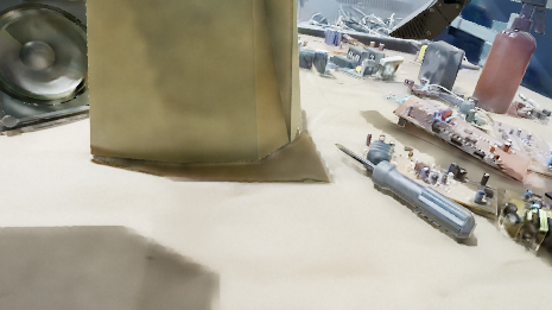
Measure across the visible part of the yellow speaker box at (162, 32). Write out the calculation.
Actual size ≈ 12.9 cm
Edge pixels: (86, 35), (297, 28)
Apparent size = √((297 - 86)² + (35 - 28)²) = 211 px
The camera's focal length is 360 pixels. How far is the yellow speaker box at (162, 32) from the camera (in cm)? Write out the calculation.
Depth = focal length · actual size / apparent size = 360 · 12.9 / 211 = 22.0 cm
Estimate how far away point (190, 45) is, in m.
0.230
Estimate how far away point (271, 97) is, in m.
0.281
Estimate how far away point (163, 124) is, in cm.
24.5
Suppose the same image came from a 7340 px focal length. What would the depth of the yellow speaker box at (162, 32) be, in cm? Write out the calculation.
Depth = focal length · actual size / apparent size = 7340 · 12.9 / 211 = 448.7 cm
